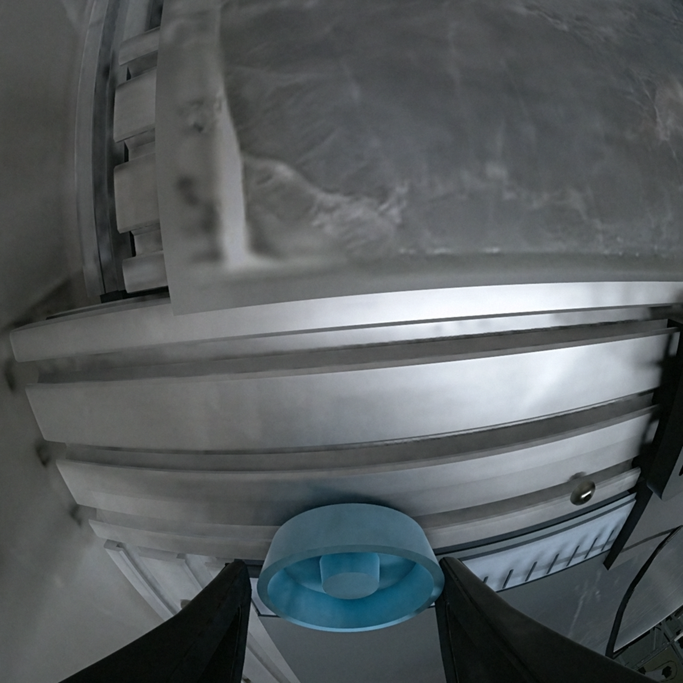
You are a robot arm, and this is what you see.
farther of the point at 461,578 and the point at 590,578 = The point at 590,578.
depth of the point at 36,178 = 8.1cm.
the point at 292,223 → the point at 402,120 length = 3.3cm.
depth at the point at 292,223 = 6.5cm.
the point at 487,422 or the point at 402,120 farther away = The point at 487,422.
